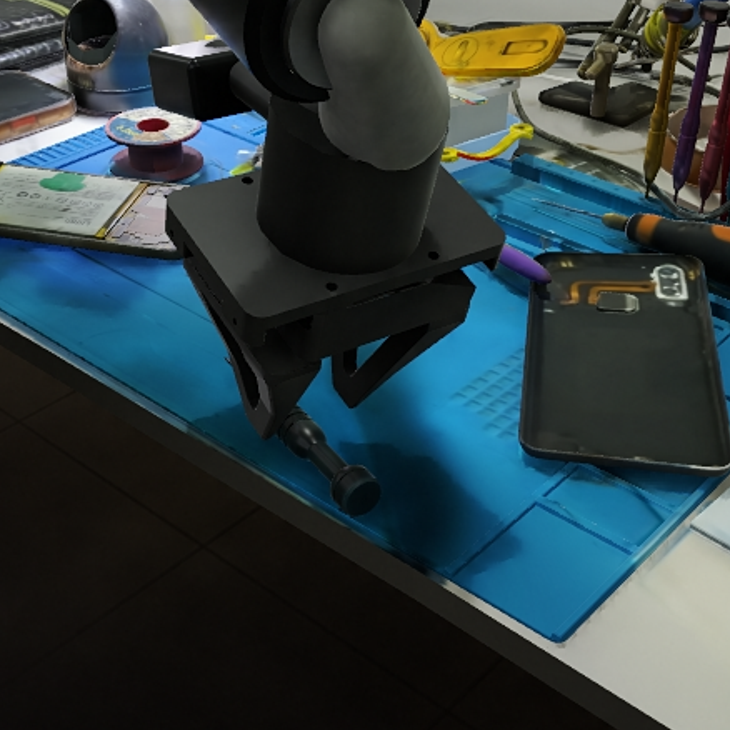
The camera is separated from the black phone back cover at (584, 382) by 0.524 m.
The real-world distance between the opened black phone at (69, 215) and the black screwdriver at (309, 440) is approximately 0.243 m.
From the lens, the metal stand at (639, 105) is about 0.777 m away.
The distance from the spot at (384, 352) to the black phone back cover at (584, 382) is 0.118 m.
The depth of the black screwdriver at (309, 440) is 0.473 m.
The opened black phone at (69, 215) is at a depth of 0.641 m.
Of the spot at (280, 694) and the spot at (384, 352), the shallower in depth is the spot at (384, 352).
